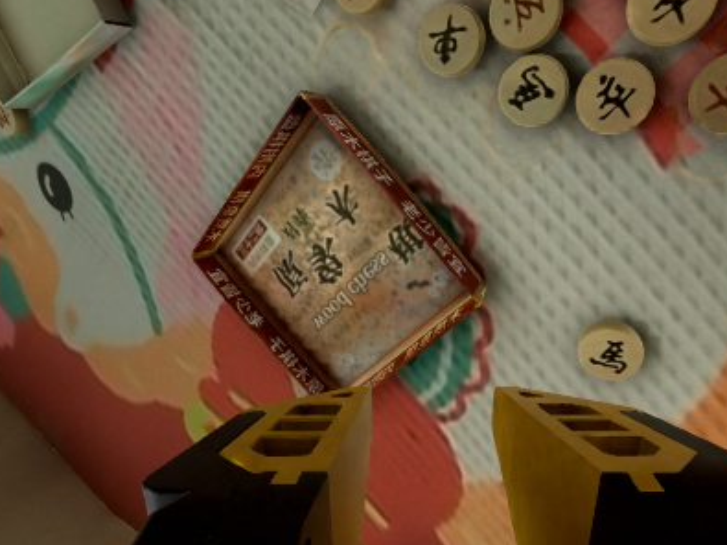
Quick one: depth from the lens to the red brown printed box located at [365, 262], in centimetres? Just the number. 24.4
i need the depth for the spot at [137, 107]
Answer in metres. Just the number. 0.281
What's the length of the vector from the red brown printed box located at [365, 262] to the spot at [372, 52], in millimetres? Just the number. 101
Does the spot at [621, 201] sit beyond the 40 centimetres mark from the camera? No.
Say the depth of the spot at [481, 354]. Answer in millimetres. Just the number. 232
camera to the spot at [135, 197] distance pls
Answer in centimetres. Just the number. 31.0
